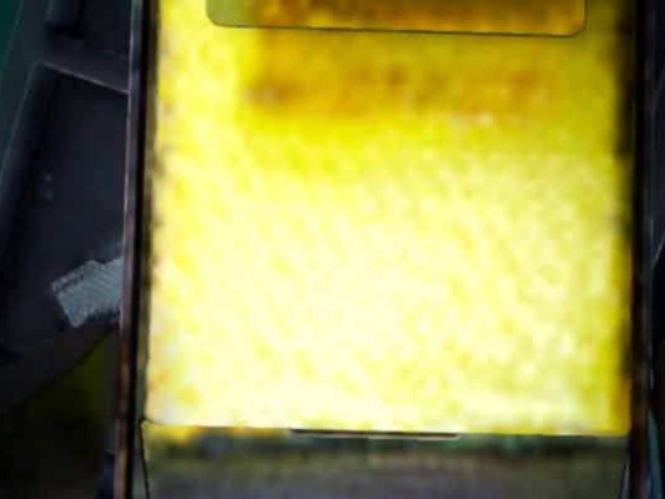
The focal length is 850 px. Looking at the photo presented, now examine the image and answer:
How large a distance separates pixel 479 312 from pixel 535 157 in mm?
21

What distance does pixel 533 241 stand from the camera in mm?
110

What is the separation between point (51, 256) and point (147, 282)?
0.187 m

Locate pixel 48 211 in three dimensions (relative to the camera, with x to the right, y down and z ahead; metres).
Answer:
(-0.096, -0.013, 0.286)

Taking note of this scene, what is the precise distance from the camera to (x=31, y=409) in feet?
0.265

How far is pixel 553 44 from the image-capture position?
0.112 meters

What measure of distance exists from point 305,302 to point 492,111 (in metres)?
0.035

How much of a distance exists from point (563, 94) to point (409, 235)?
27mm

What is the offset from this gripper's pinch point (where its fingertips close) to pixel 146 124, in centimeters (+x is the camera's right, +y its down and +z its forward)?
(-3.0, -3.3, 0.2)

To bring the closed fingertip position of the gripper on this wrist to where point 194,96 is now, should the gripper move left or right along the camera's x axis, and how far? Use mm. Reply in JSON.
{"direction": "left", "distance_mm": 23}

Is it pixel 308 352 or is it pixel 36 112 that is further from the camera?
pixel 36 112

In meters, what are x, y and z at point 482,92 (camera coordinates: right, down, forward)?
(0.019, -0.020, 0.111)

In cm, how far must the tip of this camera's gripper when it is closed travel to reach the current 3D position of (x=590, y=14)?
5.5

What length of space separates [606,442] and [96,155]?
0.213 metres

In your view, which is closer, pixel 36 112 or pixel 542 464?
pixel 542 464

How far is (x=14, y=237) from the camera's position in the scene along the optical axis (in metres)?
0.289

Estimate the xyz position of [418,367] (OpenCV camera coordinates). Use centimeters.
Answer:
(1.1, 1.5, 10.9)

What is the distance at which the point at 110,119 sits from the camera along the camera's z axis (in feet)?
0.920

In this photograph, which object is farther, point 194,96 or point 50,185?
point 50,185

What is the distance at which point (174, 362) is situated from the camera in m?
0.108

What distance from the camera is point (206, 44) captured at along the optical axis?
110 millimetres

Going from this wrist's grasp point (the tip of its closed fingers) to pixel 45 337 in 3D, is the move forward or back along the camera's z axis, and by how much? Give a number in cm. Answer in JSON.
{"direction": "forward", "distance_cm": 17.5}

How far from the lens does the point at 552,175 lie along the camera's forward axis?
11.1cm

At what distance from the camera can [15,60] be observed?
26.9 cm

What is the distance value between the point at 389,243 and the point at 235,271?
0.020 metres
